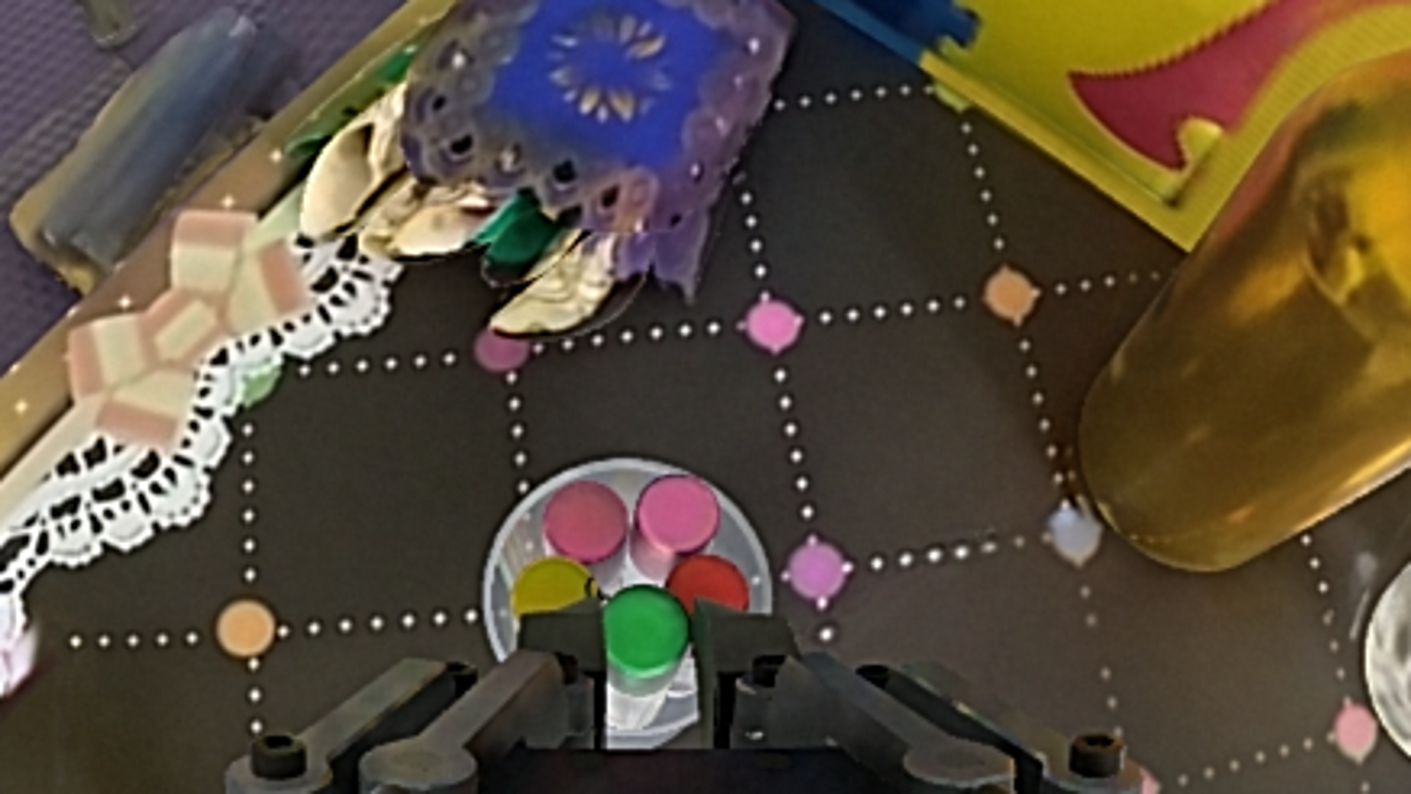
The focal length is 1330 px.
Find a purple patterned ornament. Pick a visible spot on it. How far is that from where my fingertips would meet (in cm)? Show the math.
Where the fingertips would meet: at (641, 611), depth ≈ 22.9 cm
Purple patterned ornament: at (498, 121), depth ≈ 35.3 cm
Forward = object depth - fingertip depth = 35.3 - 22.9 = 12.4 cm
Right of the fingertips ≈ -3.4 cm
Down from the fingertips ≈ -9.7 cm
Distance = √(forward² + right² + down²) = √(12.4² + (-3.4)² + (-9.7)²) = 16.1 cm
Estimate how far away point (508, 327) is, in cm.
34.3
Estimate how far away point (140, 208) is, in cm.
62.0
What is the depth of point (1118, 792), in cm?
10.9
